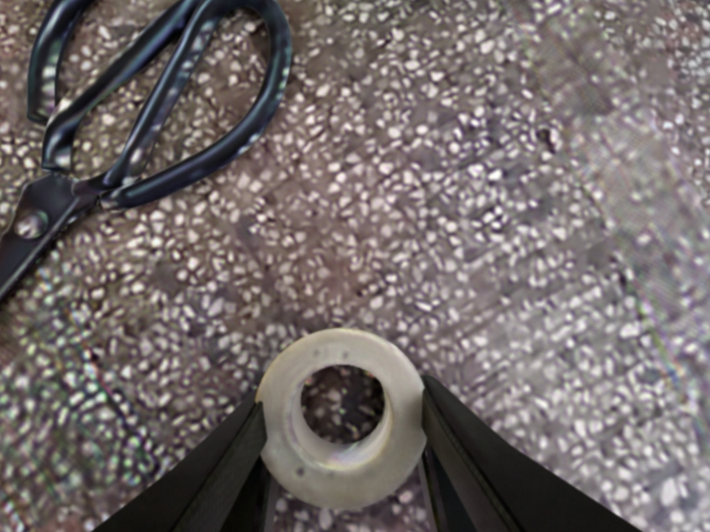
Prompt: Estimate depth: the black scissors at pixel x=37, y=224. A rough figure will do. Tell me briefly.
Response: About 4 inches.

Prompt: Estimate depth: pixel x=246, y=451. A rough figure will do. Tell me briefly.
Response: About 3 inches.

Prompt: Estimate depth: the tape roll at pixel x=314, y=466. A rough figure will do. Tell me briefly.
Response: About 3 inches.

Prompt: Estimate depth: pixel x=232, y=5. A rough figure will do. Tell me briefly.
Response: About 5 inches.

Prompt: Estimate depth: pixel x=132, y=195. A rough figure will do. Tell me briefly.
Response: About 4 inches.

